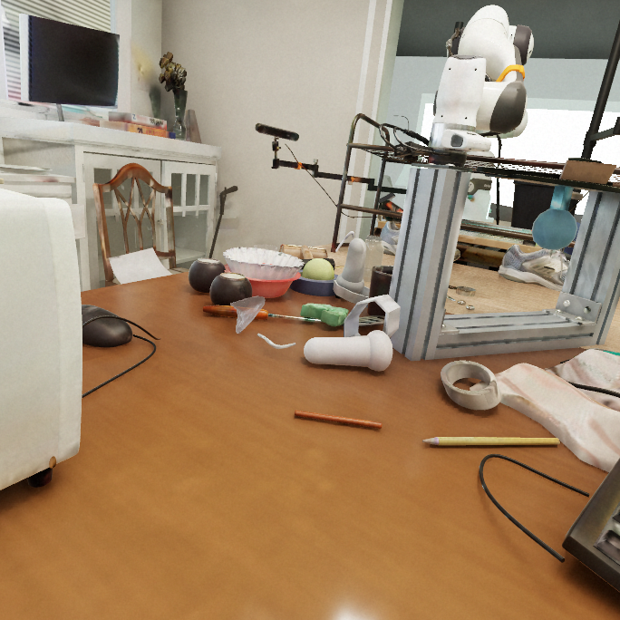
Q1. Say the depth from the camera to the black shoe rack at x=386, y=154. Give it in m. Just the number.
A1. 1.362

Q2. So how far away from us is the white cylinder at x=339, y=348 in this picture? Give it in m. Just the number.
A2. 0.567

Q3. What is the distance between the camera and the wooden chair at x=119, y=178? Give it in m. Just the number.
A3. 1.926

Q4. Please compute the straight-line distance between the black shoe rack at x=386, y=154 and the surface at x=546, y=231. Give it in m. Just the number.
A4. 0.754

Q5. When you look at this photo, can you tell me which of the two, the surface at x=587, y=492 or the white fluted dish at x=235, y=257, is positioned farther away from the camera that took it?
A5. white fluted dish at x=235, y=257

